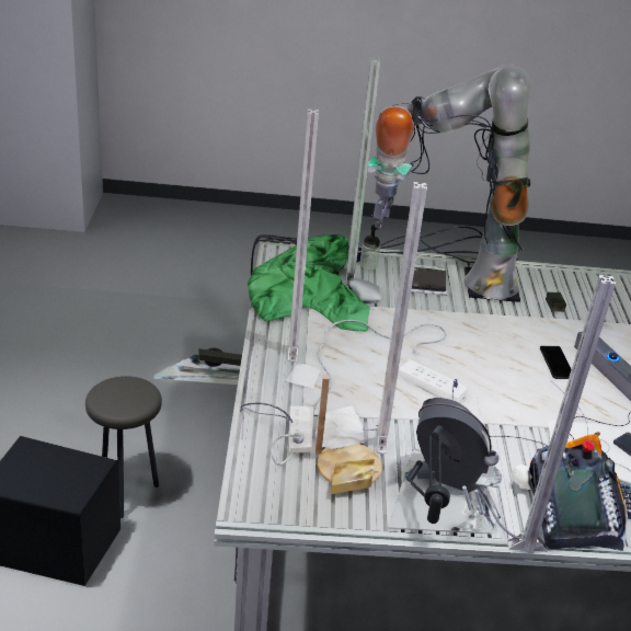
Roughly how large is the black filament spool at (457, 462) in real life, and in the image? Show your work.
Actual span ≈ 31.1 cm
Edges: (440, 531), (471, 413)
Span in the image = √((471 − 440)² + (531 − 413)²) = 122 px
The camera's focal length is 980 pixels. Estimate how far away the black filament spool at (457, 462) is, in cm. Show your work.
Distance from the camera = focal length × actual span ÷ span in the image = 980 × 31.1 ÷ 122 = 249.8 cm
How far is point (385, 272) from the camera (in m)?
3.55
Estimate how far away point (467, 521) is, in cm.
252.9
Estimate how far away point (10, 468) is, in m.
3.09
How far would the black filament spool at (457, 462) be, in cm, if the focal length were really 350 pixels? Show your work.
Distance from the camera = focal length × actual span ÷ span in the image = 350 × 31.1 ÷ 122 = 89.2 cm
